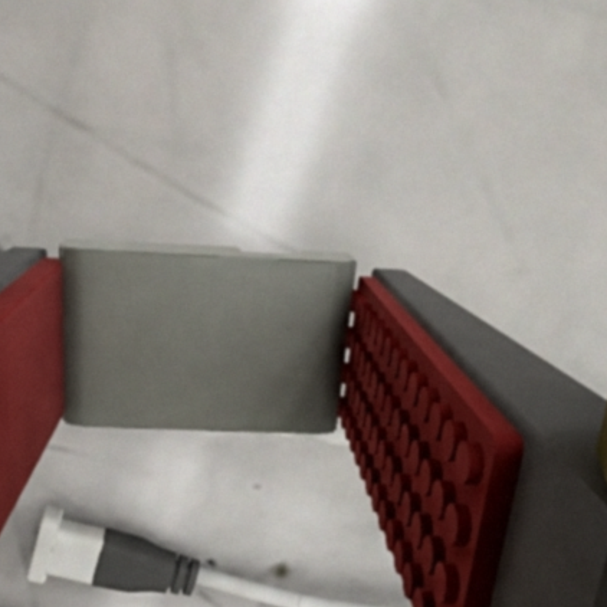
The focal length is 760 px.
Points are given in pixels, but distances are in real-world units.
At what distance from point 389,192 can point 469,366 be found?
0.340ft

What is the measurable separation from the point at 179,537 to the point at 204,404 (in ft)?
0.281

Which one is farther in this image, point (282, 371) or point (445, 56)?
point (445, 56)

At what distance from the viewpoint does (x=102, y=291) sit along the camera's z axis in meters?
0.098

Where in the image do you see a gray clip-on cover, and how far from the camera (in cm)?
(157,314), 10.0 cm

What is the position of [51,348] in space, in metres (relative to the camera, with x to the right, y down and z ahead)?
(-0.032, 0.006, 0.092)

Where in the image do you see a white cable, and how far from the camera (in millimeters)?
(95, 560), 165 millimeters

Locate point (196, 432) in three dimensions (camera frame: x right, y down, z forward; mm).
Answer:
(-25, 30, 171)

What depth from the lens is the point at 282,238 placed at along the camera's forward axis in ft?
0.537

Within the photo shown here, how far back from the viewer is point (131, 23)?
150 millimetres

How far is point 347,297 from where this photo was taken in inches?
4.09

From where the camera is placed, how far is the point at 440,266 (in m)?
0.171

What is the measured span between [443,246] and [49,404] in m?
0.102

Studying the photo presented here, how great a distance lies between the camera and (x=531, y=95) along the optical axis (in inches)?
6.51

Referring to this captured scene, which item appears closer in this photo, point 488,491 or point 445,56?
point 488,491

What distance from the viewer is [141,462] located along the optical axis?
0.559 ft

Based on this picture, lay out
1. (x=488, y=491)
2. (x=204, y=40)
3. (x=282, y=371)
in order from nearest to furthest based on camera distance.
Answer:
(x=488, y=491) → (x=282, y=371) → (x=204, y=40)

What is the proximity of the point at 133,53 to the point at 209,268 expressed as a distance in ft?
0.231

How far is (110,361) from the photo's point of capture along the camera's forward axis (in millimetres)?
100
